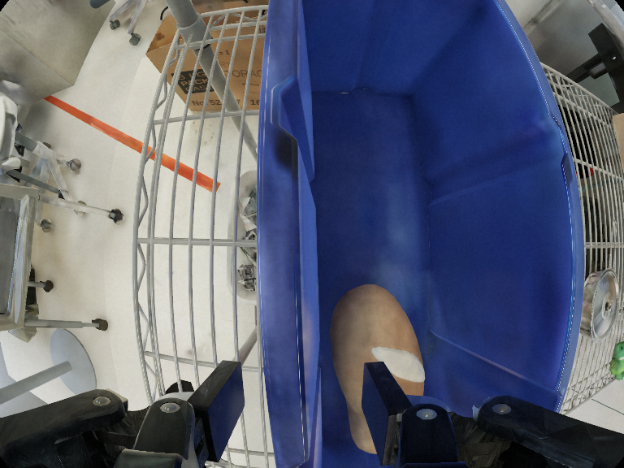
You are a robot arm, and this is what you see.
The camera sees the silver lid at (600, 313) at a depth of 175 mm.
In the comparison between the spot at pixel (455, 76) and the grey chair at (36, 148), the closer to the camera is the spot at pixel (455, 76).
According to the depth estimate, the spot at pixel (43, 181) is 802 mm from the camera.
